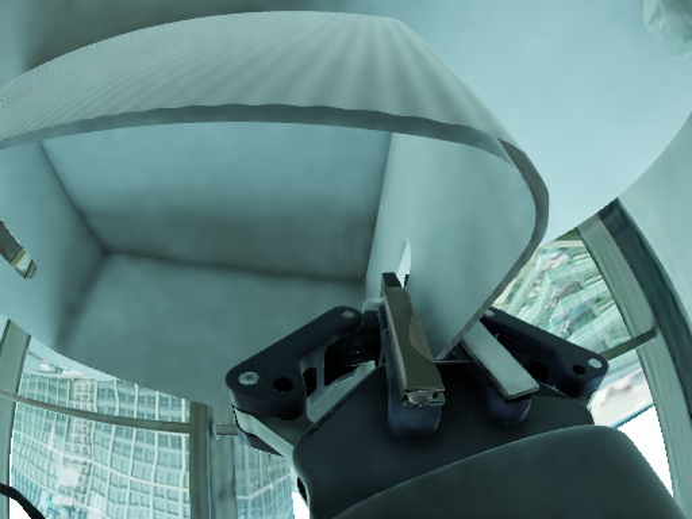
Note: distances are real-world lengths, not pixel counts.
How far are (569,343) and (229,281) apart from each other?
0.325 m

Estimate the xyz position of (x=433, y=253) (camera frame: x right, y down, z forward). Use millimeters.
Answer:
(30, -2, 107)

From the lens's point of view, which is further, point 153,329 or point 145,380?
point 153,329

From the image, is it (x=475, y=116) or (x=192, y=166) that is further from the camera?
(x=192, y=166)

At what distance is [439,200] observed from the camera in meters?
0.101

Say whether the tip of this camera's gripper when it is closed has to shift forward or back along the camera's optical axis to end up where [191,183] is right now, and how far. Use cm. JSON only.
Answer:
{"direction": "forward", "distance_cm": 8.2}

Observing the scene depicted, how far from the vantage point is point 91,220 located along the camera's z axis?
0.974 feet

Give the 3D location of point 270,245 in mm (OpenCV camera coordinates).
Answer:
(-76, -14, 310)

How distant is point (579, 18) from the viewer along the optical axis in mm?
173

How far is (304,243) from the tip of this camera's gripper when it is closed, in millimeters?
157

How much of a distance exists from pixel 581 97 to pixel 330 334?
36.4cm

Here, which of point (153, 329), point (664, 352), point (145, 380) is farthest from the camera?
point (664, 352)

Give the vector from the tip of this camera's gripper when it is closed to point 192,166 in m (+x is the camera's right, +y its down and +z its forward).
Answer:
(-0.158, -0.095, 0.068)

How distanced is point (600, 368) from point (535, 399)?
3.2 centimetres

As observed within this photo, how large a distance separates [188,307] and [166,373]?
78 millimetres

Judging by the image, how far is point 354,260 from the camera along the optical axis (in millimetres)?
318

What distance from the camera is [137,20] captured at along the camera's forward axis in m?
0.157

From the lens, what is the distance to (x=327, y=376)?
0.113 m

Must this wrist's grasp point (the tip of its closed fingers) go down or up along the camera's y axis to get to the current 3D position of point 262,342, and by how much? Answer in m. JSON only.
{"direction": "down", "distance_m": 0.067}

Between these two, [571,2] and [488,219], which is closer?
[488,219]

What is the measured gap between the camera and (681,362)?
1.791ft

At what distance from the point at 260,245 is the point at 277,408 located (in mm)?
253

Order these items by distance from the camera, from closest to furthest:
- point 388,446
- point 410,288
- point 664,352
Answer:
1. point 388,446
2. point 410,288
3. point 664,352

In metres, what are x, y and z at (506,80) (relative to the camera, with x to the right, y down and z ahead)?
(0.152, -0.170, 0.237)

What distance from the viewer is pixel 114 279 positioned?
324mm

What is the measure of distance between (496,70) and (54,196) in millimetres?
478

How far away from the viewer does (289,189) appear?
0.251 metres
